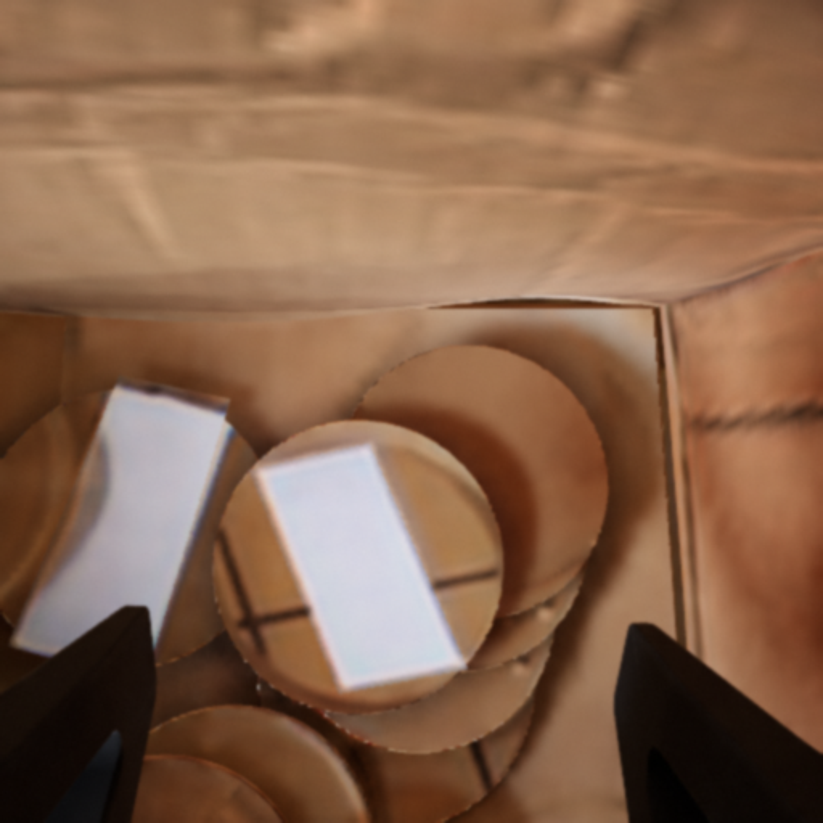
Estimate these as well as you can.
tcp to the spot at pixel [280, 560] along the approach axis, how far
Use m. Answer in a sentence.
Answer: In the gripper's forward direction, the gap from the tips to the spot at pixel [280, 560] measures 0.039 meters.
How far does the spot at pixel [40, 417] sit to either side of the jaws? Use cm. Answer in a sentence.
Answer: Taken left-right from the claw, the spot at pixel [40, 417] is located 6.6 centimeters to the left.
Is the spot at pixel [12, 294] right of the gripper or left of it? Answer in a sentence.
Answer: With respect to the fingers, the spot at pixel [12, 294] is located on the left.
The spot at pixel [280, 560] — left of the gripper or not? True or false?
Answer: True
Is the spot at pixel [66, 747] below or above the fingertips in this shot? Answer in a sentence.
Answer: The spot at pixel [66, 747] appears below the fingertips in the shot.
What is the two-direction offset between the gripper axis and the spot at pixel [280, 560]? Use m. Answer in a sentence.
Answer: It's 0.019 meters to the left and 0.015 meters down in the gripper's frame.
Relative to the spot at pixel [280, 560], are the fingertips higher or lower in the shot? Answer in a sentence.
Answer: The fingertips are lower in the shot.
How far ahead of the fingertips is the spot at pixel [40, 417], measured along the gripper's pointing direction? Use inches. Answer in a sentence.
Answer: Looking down the gripper's axis, the fingertips are behind the spot at pixel [40, 417] by 2.5 inches.
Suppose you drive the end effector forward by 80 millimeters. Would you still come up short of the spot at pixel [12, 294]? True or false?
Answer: False
